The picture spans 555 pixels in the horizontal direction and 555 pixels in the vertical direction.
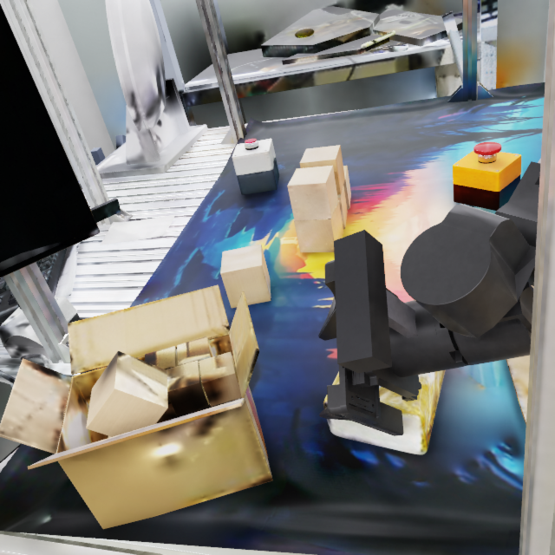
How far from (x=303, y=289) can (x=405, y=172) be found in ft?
1.28

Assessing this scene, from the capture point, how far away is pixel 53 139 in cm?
56.9

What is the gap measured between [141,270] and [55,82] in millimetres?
368

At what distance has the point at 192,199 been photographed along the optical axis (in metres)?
1.09

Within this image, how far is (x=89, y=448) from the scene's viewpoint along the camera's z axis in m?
0.38

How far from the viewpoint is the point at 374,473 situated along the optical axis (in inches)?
18.84

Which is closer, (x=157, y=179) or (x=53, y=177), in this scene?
(x=53, y=177)

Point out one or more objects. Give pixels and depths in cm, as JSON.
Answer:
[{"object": "wooden block", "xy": [248, 274], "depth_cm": 70.7}, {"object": "white button box", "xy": [256, 157], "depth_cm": 100.5}]

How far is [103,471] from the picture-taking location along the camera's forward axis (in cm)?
44.3

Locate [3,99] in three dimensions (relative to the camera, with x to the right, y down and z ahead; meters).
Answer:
(-0.274, -0.178, 0.526)

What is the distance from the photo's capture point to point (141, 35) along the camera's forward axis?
113.8cm

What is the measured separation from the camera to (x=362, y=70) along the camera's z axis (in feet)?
5.01

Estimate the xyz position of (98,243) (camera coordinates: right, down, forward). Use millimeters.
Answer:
(-342, -65, 1008)

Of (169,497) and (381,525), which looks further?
(169,497)

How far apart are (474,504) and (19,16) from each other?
959 millimetres

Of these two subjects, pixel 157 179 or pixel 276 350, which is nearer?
pixel 276 350

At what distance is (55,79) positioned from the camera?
0.94 m

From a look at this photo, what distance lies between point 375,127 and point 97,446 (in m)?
1.03
